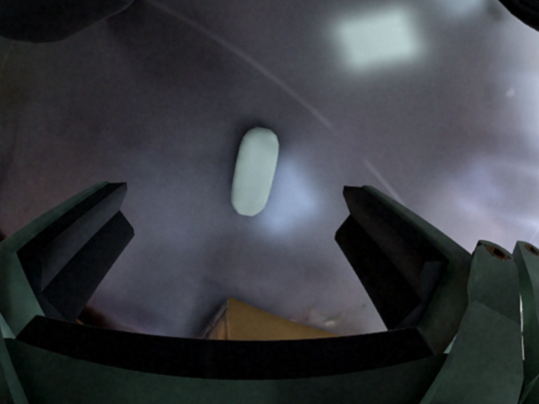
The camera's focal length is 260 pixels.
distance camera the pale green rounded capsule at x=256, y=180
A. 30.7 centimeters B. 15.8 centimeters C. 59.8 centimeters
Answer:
B. 15.8 centimeters
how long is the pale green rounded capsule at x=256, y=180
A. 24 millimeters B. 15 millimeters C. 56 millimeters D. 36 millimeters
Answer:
C. 56 millimeters
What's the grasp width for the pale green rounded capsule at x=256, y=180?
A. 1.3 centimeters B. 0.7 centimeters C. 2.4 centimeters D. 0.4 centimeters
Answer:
C. 2.4 centimeters
